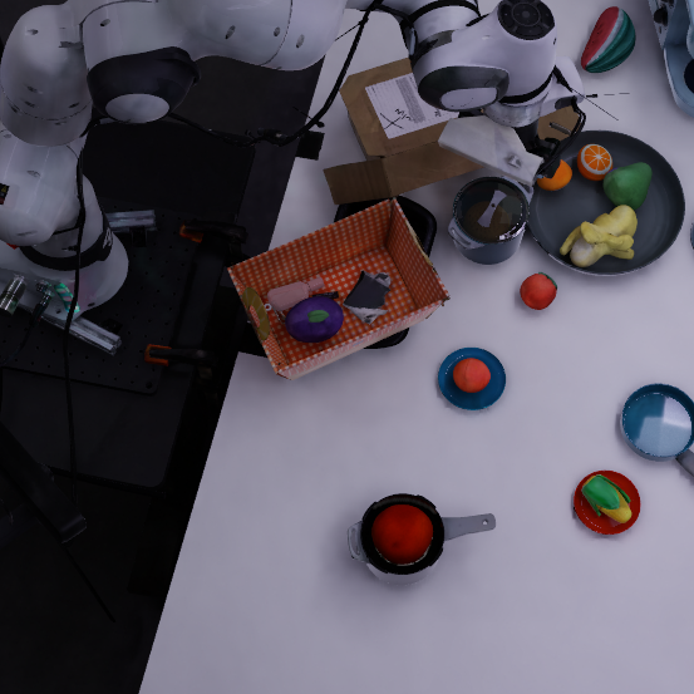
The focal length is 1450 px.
Query: Please work out how wide the glass lid at (506,216) is.
Result: My estimate is 0.11 metres.
Query: Does the watermelon slice toy at (619,28) surpass 0.03 metres in width? Yes or no?
Result: Yes
Query: Measure longest side of the watermelon slice toy at (619,28).
Result: 0.11 metres or so.
